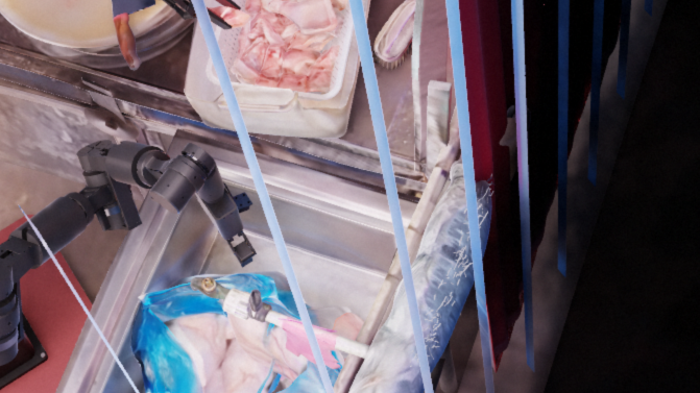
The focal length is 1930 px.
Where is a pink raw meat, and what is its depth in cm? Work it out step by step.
Location: (313, 11)
Endpoints: (299, 1), (308, 35)
Span in pixels = √((308 − 299)² + (35 − 1)²) = 35 px
Real span ≈ 6.6 cm
Distance from the camera = focal length × real span ÷ span in pixels = 1930 × 6.6 ÷ 35 = 363.9 cm
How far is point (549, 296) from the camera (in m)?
4.159
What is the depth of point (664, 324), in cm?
410.4
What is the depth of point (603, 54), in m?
4.214
